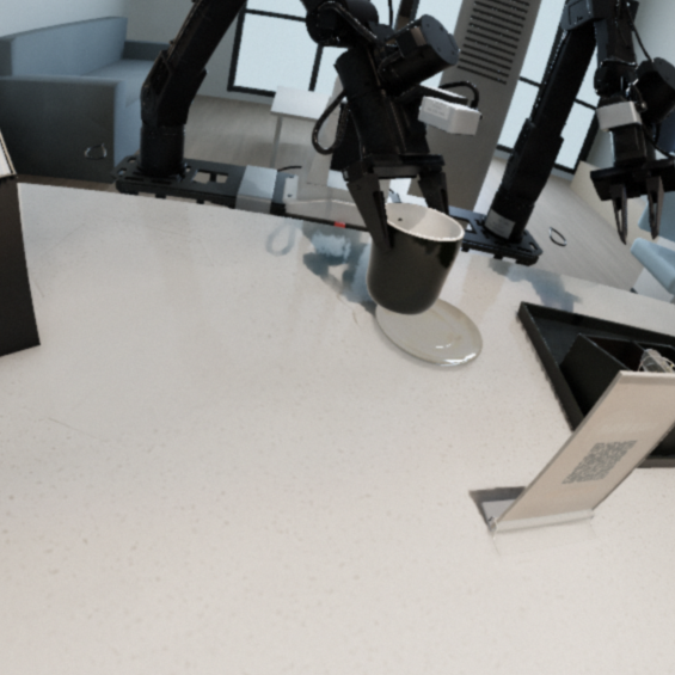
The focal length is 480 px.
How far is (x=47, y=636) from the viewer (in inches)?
7.36

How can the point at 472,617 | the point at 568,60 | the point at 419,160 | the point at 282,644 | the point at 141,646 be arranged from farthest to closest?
the point at 568,60, the point at 419,160, the point at 472,617, the point at 282,644, the point at 141,646

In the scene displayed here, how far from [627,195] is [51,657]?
0.659m

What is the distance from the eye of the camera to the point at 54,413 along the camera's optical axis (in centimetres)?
29.8

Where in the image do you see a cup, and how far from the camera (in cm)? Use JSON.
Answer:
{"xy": [424, 256], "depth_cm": 42.4}

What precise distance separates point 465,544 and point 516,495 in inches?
2.75

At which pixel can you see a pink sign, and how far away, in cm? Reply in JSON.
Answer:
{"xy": [646, 407], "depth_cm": 24.5}

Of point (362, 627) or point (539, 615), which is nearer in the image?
point (362, 627)

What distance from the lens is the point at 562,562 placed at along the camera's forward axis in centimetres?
30.4

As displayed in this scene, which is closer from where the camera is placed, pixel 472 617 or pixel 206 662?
pixel 206 662

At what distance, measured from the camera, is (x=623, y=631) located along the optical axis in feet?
0.856

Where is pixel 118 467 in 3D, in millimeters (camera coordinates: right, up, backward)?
(-142, -88, -284)

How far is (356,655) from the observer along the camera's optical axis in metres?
0.229

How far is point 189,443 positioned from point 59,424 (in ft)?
0.314

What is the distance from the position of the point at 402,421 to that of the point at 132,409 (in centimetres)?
21.0

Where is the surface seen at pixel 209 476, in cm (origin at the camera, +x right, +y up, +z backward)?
(-8.3, -9.3, -30.0)

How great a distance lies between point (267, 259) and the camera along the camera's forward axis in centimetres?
52.5

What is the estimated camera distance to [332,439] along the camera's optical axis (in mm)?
352

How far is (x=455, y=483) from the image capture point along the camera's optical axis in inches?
13.55

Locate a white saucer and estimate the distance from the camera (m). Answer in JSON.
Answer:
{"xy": [462, 341], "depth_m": 0.479}
